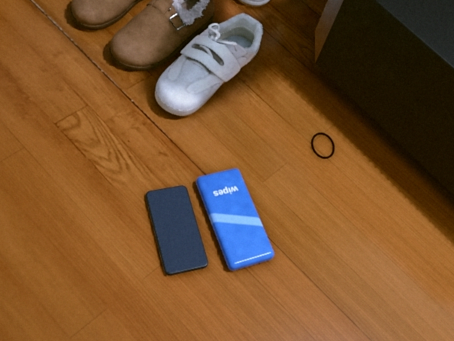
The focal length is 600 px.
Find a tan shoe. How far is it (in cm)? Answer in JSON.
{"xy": [146, 50], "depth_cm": 109.9}
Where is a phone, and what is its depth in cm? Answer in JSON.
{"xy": [187, 242], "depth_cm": 94.9}
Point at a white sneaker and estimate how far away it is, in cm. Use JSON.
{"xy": [230, 39], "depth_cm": 118.5}
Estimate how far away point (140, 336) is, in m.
0.867
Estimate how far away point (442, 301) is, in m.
0.994
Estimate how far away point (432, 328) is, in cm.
96.5
